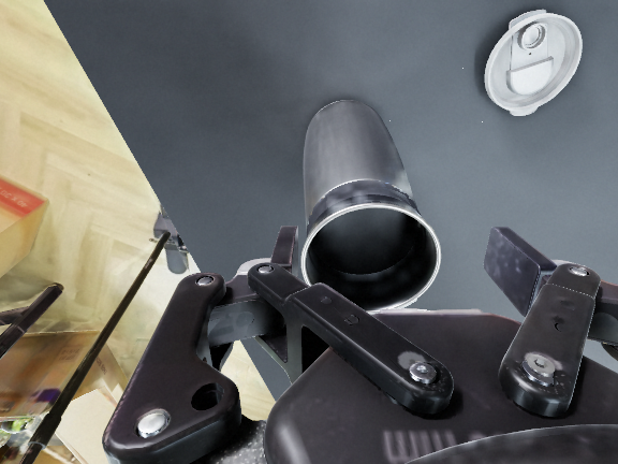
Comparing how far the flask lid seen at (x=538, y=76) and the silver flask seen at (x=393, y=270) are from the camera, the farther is the flask lid.
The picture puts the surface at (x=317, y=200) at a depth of 0.224 meters.
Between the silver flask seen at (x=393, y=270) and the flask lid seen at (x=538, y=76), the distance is 0.267 meters.
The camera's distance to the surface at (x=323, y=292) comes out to 0.090 meters.
